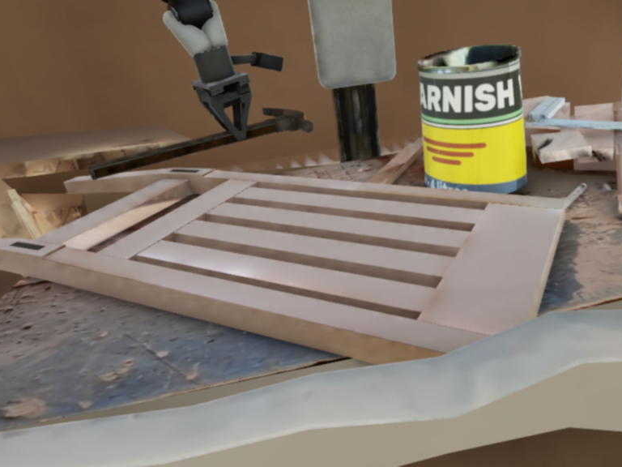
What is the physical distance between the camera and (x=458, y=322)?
0.440m

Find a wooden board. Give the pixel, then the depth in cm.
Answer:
(528, 128), 78.5 cm

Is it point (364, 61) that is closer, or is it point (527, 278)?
point (527, 278)

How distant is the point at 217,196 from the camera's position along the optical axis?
2.679 feet

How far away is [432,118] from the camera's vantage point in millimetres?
759

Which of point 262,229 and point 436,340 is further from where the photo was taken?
point 262,229

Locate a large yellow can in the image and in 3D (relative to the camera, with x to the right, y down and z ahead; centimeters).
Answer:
[473,131], at (23.9, -15.0, 72.2)

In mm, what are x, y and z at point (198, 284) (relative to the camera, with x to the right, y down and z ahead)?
(-125, 57, 569)

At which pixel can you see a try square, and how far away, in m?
(548,111), 0.829 m

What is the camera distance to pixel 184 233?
705mm

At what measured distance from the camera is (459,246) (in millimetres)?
565

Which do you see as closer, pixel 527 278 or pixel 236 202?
pixel 527 278

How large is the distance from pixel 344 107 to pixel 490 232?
0.709 metres

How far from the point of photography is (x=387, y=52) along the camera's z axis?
1051 mm

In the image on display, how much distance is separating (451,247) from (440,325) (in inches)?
5.91

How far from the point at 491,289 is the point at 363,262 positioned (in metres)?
0.146

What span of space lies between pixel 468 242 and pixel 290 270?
208 millimetres

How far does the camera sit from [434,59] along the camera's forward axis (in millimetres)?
820

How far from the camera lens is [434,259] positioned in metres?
0.547

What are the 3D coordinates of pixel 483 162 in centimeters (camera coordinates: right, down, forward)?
(25.9, -10.6, 73.4)
